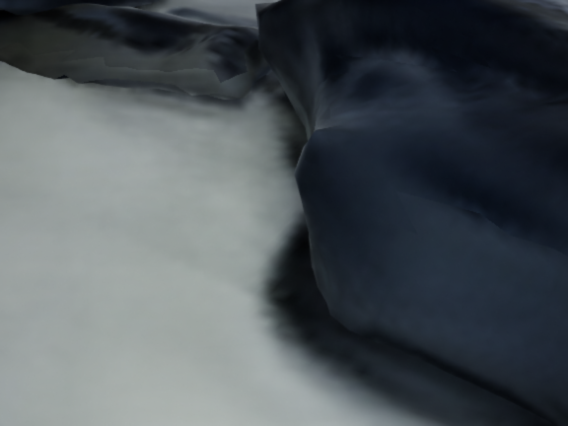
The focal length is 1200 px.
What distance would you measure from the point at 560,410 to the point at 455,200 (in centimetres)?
4.8

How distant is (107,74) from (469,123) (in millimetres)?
130

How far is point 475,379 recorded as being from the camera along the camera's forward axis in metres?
0.243

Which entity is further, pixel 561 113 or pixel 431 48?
pixel 431 48

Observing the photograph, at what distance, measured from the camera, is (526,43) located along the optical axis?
27.5 cm

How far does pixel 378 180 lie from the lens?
0.256m

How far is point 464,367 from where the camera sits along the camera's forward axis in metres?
0.243

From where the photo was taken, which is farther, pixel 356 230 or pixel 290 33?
pixel 290 33

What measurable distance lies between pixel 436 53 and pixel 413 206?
4.8cm

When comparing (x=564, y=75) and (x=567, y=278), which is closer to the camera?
(x=567, y=278)

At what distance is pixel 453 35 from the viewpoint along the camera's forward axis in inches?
11.10

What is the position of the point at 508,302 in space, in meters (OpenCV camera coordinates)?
(0.044, 0.017, 0.235)

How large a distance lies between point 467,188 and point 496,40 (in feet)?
0.151

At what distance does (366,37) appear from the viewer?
0.296m

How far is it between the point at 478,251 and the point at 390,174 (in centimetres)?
2.7

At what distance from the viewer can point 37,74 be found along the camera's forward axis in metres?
0.362

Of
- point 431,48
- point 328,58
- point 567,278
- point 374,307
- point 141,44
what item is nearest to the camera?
point 567,278

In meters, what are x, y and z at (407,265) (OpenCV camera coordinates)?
(0.026, 0.011, 0.249)

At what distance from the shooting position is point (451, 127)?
0.261m

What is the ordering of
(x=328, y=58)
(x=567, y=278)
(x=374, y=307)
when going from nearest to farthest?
(x=567, y=278), (x=374, y=307), (x=328, y=58)

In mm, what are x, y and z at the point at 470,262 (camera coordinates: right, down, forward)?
(38, 10, 242)

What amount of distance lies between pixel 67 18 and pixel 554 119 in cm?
17.6

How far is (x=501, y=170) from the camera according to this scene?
249 mm
